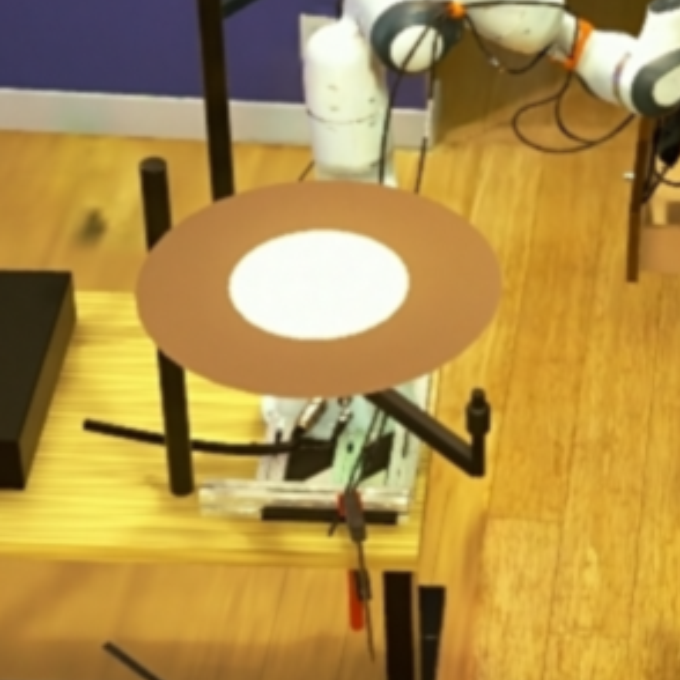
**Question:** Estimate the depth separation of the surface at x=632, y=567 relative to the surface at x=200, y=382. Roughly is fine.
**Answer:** 2 ft

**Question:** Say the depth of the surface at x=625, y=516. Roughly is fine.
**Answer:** 16 ft

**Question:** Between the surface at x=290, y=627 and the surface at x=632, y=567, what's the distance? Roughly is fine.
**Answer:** 2 ft

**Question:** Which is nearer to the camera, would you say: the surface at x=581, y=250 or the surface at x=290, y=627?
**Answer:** The surface at x=290, y=627

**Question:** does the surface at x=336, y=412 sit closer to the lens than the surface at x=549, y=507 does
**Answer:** Yes

